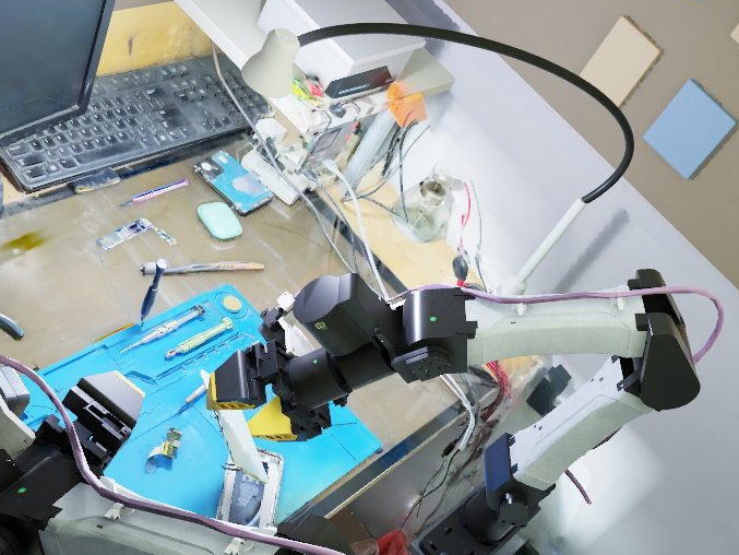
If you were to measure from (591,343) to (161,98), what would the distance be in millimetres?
817

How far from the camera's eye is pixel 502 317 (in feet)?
3.425

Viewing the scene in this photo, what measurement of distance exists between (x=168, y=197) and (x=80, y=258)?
7.24 inches

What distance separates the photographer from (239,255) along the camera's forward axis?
1.486 meters

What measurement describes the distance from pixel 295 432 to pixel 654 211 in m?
0.632

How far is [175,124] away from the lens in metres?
1.575

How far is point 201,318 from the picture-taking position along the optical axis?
1.377 meters

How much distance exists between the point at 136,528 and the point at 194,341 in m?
0.609

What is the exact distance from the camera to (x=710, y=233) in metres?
1.416

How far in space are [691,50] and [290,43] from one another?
562 mm

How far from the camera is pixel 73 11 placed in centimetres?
127.5

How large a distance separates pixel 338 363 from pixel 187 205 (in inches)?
20.15

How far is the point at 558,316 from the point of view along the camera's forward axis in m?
1.041

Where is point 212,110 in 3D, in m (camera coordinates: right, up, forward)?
(-0.233, 0.247, 1.638)

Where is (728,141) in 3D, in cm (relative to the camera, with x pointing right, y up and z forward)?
(46.7, 17.7, 136.0)

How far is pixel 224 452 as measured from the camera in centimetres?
125.6

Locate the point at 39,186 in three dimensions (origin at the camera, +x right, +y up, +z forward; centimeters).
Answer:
(-41.6, 11.3, 140.0)

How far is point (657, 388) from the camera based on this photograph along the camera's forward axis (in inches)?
42.04
